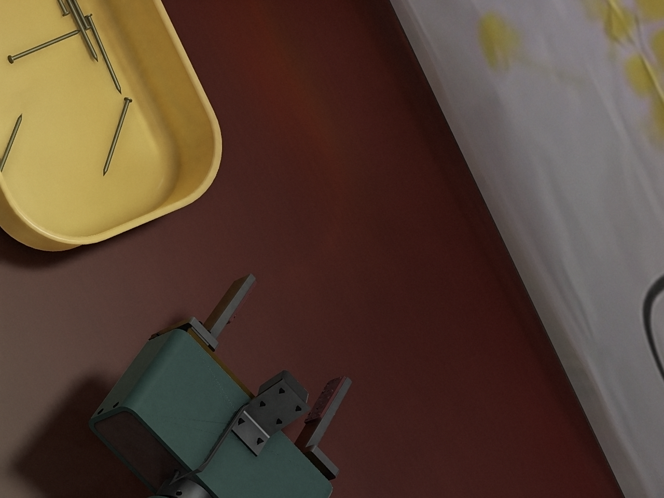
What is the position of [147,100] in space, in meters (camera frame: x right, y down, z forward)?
(-0.128, -0.103, 1.670)

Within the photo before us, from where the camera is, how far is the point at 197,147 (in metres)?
1.642

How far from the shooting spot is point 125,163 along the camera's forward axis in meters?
1.655

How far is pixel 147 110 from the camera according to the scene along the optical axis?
1.670 meters

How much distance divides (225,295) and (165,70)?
0.179m

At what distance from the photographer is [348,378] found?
1596 millimetres

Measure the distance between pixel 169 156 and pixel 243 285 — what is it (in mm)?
149

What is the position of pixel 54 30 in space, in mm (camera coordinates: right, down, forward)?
(-191, -150, 1657)

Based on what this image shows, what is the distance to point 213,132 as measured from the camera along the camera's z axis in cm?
162.4

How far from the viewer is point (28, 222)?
1547mm

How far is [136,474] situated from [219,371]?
0.270 ft

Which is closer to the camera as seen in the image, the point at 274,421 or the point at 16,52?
the point at 274,421

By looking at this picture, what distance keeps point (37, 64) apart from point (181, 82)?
100 mm

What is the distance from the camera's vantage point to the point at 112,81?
1.667m

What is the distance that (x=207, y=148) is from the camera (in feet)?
5.346
